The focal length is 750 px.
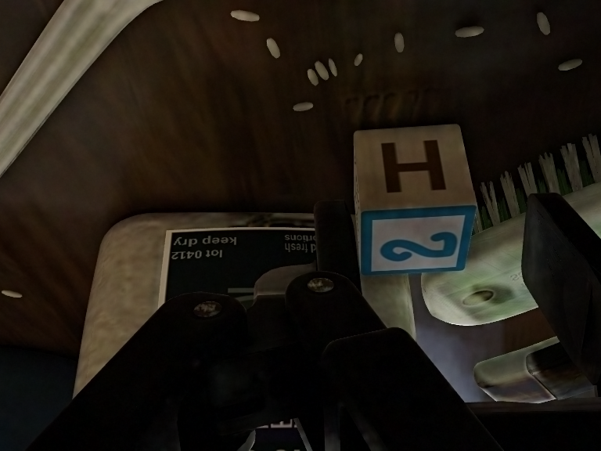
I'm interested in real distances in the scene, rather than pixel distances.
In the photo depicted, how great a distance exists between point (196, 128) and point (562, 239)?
0.109m

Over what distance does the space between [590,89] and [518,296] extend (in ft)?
0.217

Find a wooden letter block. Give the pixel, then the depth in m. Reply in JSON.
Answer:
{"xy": [420, 189], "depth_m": 0.195}

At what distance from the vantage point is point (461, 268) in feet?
0.695

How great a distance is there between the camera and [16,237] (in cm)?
24.9

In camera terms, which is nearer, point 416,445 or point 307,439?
point 416,445

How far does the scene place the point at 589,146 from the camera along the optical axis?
215mm

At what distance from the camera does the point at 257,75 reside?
0.196m

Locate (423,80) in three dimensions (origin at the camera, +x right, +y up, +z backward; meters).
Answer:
(0.033, 0.039, -0.198)

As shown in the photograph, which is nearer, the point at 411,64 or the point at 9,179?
the point at 411,64

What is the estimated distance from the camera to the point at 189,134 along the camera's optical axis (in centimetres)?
21.3

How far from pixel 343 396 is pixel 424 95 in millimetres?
125

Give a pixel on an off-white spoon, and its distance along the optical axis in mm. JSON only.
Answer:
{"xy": [20, 111], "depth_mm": 199}

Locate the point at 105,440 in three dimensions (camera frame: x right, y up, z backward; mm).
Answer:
(-23, -26, -89)

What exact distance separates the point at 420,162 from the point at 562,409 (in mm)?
113

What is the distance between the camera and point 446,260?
209 mm

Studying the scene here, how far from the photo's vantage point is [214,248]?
223 millimetres

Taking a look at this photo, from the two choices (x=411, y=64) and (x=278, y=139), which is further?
(x=278, y=139)

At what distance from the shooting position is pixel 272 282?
13.5cm
